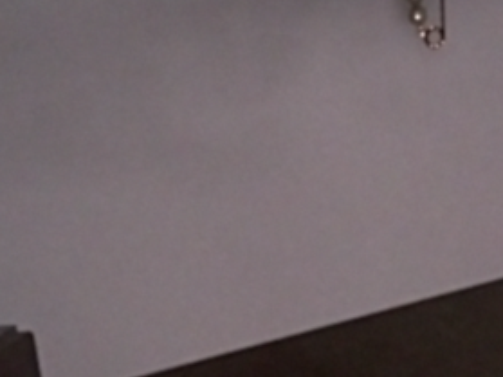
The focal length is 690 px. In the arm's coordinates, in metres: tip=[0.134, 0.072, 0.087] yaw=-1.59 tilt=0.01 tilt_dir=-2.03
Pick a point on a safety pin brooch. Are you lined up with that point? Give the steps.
Safety pin brooch: pixel (420, 18)
Where the gripper would land: (359, 218)
Gap right in the image ≈ 0.020 m
Gap up in the image ≈ 0.056 m
Image right, in the arm's axes = (cos(yaw), sin(yaw)) = (cos(-1.59), sin(-1.59)) = (-0.019, -1.000)
Image up, in the arm's axes = (-sin(yaw), cos(yaw)) = (1.000, -0.019)
Move = gap right × image right + gap up × image up = 0.020 × (-0.019, -1.000) + 0.056 × (1.000, -0.019) = (0.056, -0.021) m
Target = tip + move = (0.134, 0.072) + (0.056, -0.021) = (0.190, 0.051) m
Length of the move = √(0.056² + (-0.021)²) = 0.060 m
Lined up (within 0.02 m)? 0.060 ≥ 0.02, so no
